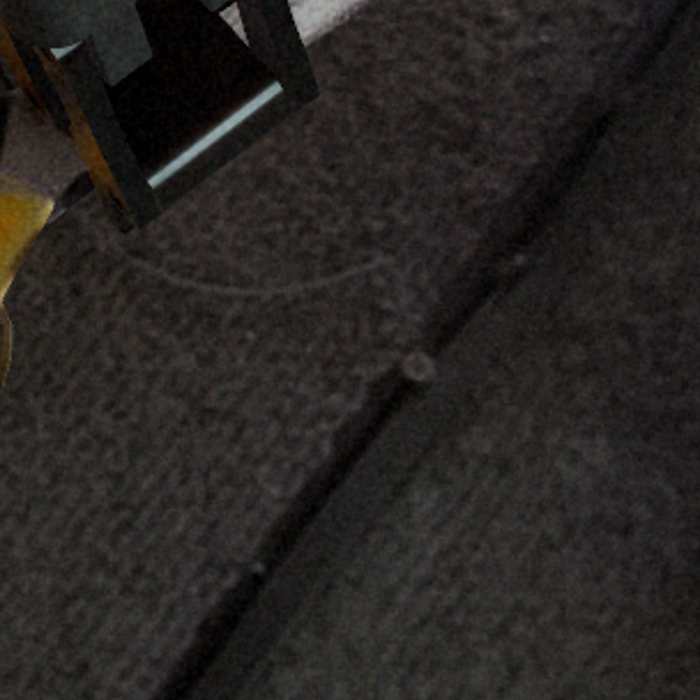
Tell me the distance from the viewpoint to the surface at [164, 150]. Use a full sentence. Looking through the camera, the surface at [164, 150] is about 40.1 centimetres away.
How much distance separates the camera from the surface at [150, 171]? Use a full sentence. The camera is separated from the surface at [150, 171] by 40.0 centimetres.
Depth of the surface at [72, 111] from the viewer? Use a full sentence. Seen from the camera, the surface at [72, 111] lies at a depth of 38.2 centimetres.
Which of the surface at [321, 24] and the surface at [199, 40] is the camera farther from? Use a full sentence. In this photo, of the surface at [321, 24] and the surface at [199, 40], the more distant one is the surface at [321, 24].
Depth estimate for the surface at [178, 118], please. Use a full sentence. Along the camera's viewing axis, the surface at [178, 118] is 40.2 centimetres out.
